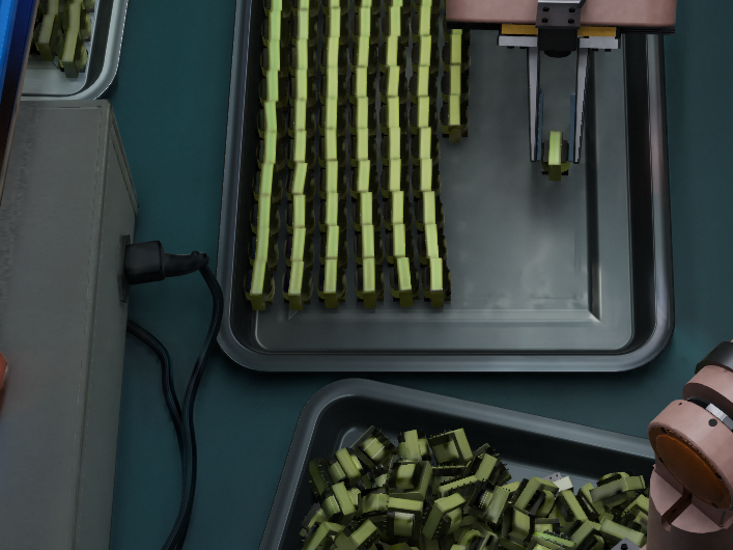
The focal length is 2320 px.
> Please report the distance between the lens and the component rows located at (367, 223).
~5.0 feet
> How far does point (144, 273) lie from the point of view of this shot?
~4.8 feet
> How far would I have to move to get from point (242, 266) to the component rows located at (367, 223) in a straight line?
~0.3 feet
> How far is point (75, 321) away from point (144, 273)?
~0.4 feet
> Range to point (625, 113)?
~5.1 feet
> Less than 10 feet from the camera: is that where point (242, 266) is?
Yes
> Tell me the distance between the camera and point (227, 500).
~4.8 feet
